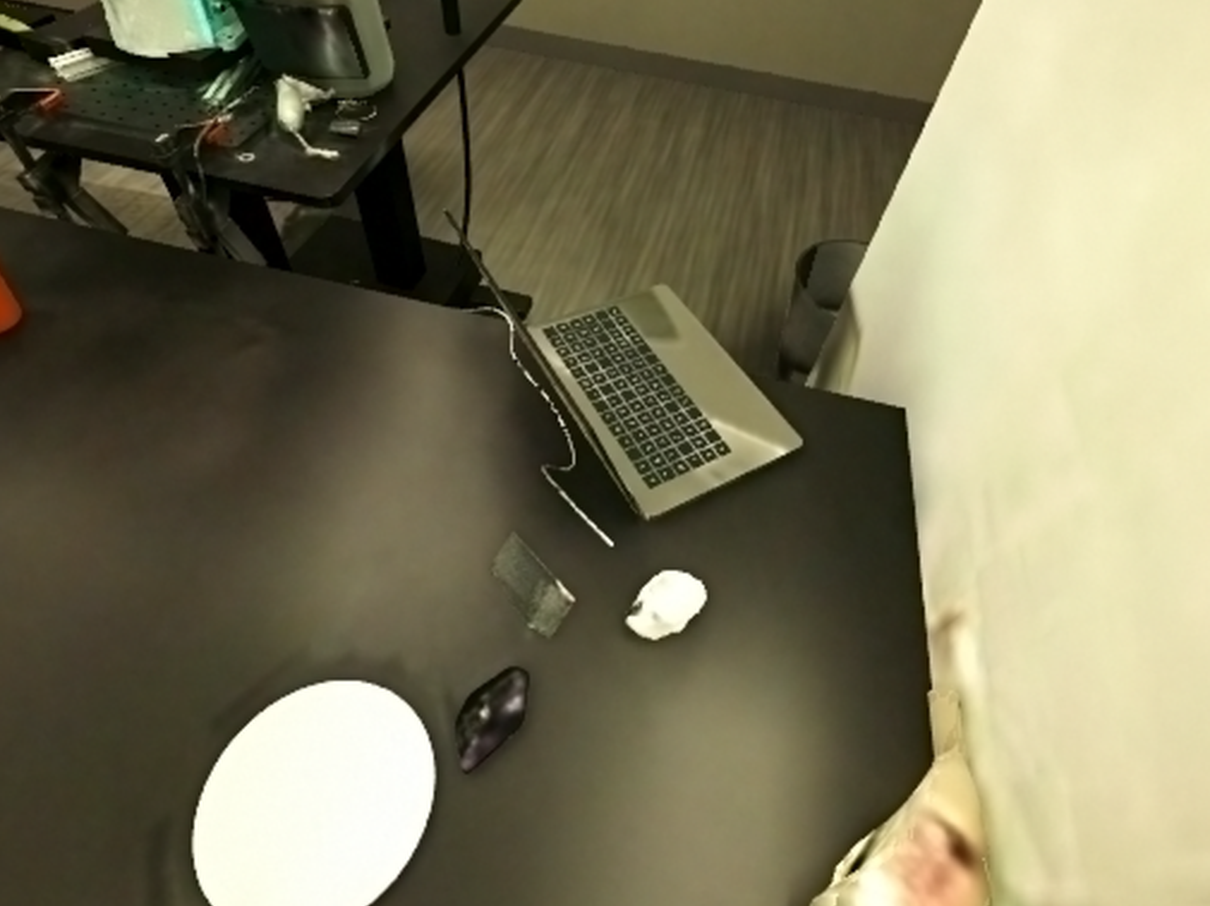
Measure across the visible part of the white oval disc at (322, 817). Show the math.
Actual span ≈ 17.0 cm
Opposite edges: (238, 733), (390, 885)
Span in pixels = √((390 − 238)² + (885 − 733)²) = 215 px
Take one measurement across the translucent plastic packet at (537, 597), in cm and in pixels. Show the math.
Actual span ≈ 9.1 cm
Opposite edges: (498, 554), (560, 622)
Span in pixels = √((560 − 498)² + (622 − 554)²) = 92 px
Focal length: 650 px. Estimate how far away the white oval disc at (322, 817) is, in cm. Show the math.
Depth = focal length × actual span ÷ span in pixels = 650 × 17.0 ÷ 215 = 51.4 cm
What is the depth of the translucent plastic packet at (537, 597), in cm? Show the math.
Depth = focal length × actual span ÷ span in pixels = 650 × 9.1 ÷ 92 = 64.3 cm
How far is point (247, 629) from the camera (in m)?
0.569
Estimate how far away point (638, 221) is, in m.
2.220
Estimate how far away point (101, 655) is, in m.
0.544
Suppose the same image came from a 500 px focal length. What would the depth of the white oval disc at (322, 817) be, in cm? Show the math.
Depth = focal length × actual span ÷ span in pixels = 500 × 17.0 ÷ 215 = 39.5 cm
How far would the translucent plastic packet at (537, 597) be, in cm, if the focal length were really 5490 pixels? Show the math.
Depth = focal length × actual span ÷ span in pixels = 5490 × 9.1 ÷ 92 = 543.0 cm
